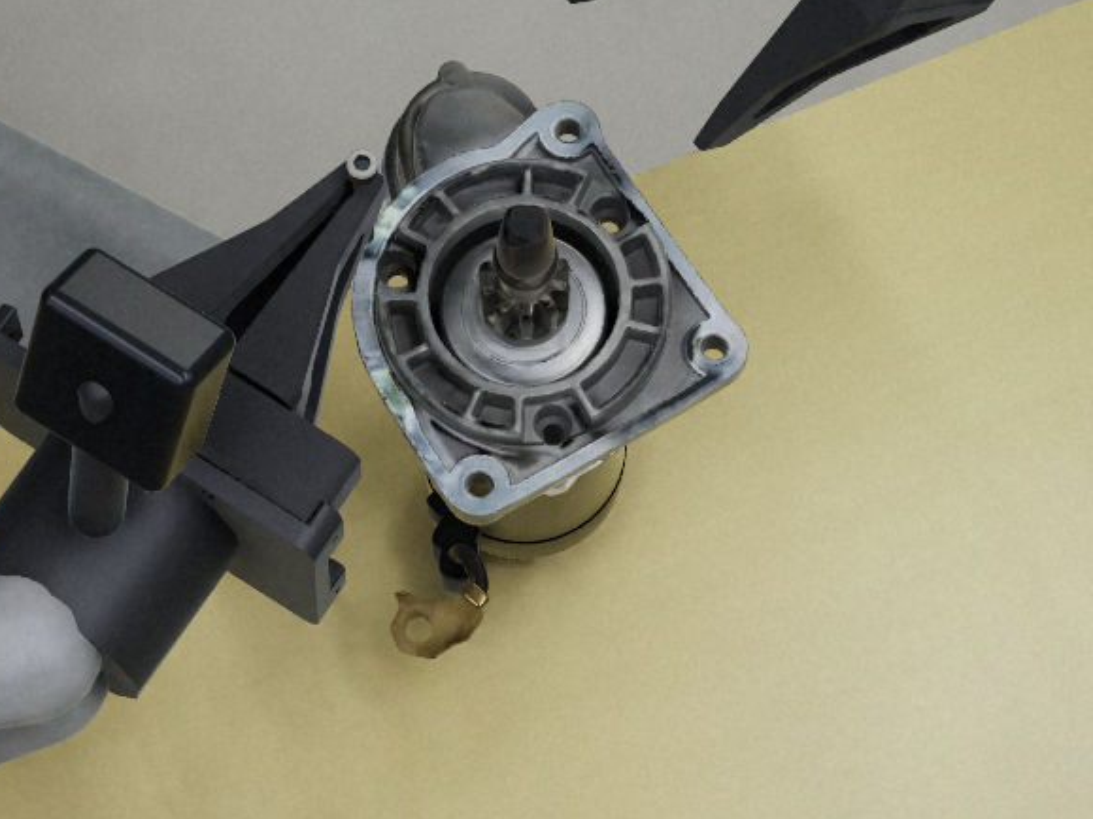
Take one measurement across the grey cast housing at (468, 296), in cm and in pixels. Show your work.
True span ≈ 9.1 cm
Opposite edges: (362, 364), (639, 190)
Span in pixels = √((639 − 362)² + (364 − 190)²) = 327 px
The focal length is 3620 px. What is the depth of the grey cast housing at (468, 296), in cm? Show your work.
Distance = focal length × true span / span in pixels = 3620 × 9.1 / 327 = 100.7 cm
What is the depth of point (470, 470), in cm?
97.7
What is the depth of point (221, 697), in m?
1.134
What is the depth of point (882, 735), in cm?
112.2
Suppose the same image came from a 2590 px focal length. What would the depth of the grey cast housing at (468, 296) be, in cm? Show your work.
Distance = focal length × true span / span in pixels = 2590 × 9.1 / 327 = 72.1 cm
